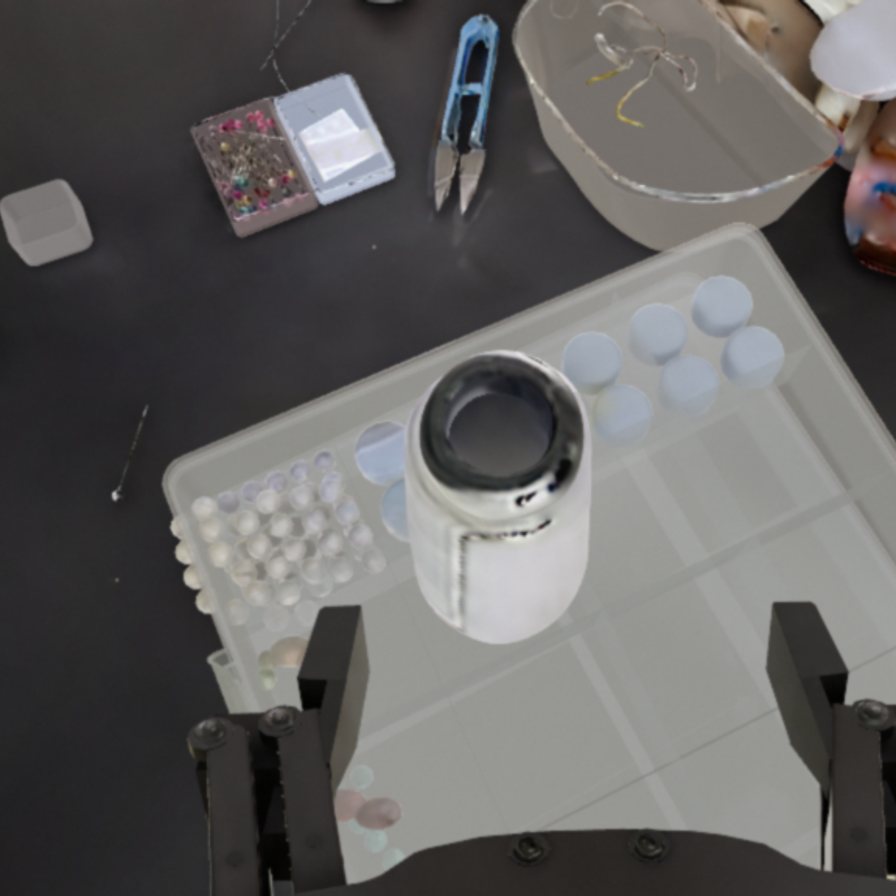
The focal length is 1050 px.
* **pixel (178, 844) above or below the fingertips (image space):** below
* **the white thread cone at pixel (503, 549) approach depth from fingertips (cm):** 4.6
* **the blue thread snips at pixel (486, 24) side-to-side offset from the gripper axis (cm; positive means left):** 2.1
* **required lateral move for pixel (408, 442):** left
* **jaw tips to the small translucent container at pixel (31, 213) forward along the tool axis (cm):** 30.6
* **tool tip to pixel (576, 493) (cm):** 4.6
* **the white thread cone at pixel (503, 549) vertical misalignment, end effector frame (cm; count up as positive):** -1.1
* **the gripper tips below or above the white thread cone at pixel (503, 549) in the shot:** below
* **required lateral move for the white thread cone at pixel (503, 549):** left
